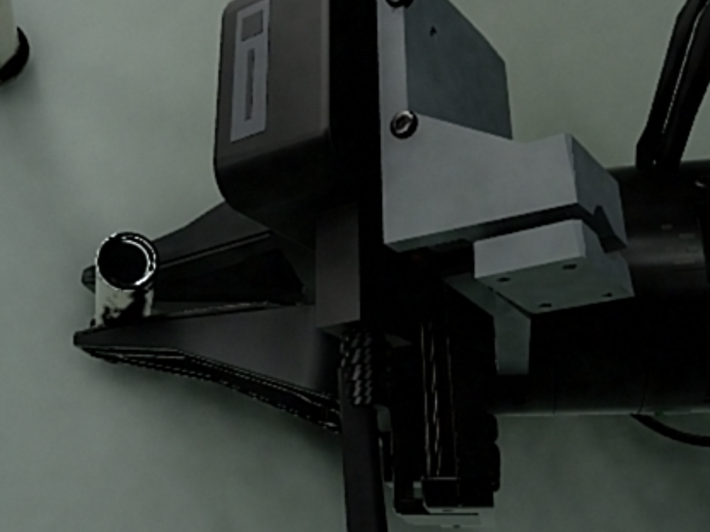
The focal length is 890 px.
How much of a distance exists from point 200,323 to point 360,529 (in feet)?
0.288

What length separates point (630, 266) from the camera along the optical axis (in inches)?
7.45

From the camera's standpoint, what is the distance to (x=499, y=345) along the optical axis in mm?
171

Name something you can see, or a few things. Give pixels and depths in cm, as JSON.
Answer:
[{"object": "silver metal pin", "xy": [125, 271], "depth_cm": 19.4}]

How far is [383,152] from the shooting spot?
135 mm

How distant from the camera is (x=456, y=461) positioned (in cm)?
17.7

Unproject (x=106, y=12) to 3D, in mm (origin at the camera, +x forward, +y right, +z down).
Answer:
(284, -82, -84)

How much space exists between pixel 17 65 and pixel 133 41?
3.8 centimetres

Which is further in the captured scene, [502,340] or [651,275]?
[651,275]

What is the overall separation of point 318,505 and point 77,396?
7.3 cm

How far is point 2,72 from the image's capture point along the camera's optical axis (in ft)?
0.866

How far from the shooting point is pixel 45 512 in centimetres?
23.3

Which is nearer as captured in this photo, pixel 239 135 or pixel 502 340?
pixel 239 135

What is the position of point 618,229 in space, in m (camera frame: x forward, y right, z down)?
(0.129, 0.037, -0.005)

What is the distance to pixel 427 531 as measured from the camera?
10.14 inches

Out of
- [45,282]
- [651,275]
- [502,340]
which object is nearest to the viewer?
[502,340]

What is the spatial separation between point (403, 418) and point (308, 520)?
0.192 feet

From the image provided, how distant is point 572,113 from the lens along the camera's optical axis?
317 mm
